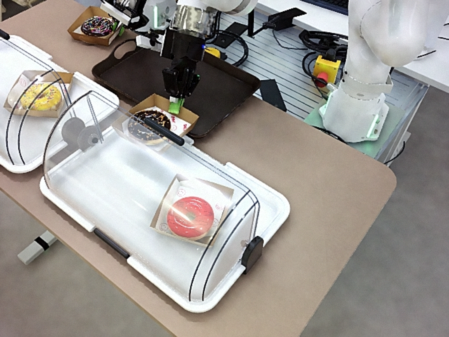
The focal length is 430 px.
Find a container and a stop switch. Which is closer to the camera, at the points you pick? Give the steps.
Container: pixel (158, 202), depth: about 71.7 cm
Stop switch: pixel (323, 71), depth: about 134.9 cm
Compare the depths: 71.7 < 134.9
Answer: container
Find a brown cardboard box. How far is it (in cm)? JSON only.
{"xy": [161, 104], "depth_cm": 100.2}
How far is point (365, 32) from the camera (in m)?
0.979
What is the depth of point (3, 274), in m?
1.748
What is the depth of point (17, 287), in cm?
171.7
